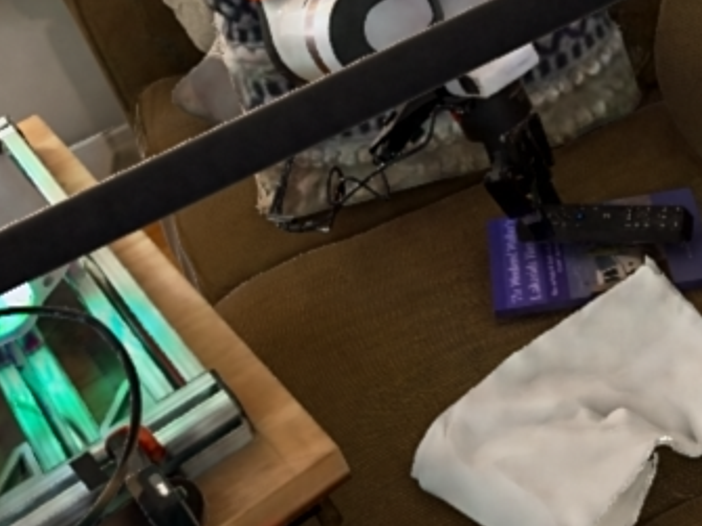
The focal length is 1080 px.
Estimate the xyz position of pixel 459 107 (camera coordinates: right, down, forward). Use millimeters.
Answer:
(106, -146, 1026)

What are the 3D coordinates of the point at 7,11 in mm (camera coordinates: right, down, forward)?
(-607, -449, 2067)

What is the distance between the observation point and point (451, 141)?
1.254 metres

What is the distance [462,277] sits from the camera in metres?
1.140

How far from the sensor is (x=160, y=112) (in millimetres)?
1617

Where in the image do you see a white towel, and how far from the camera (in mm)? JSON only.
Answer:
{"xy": [589, 453], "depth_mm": 856}

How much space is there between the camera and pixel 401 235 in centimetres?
123.5

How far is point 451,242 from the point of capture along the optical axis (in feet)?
3.938

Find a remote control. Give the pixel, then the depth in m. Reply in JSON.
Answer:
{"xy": [656, 221], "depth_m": 1.068}

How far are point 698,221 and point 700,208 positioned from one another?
0.190ft

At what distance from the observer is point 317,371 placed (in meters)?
1.072

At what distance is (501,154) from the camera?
1045mm

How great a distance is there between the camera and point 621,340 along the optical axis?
3.191 ft
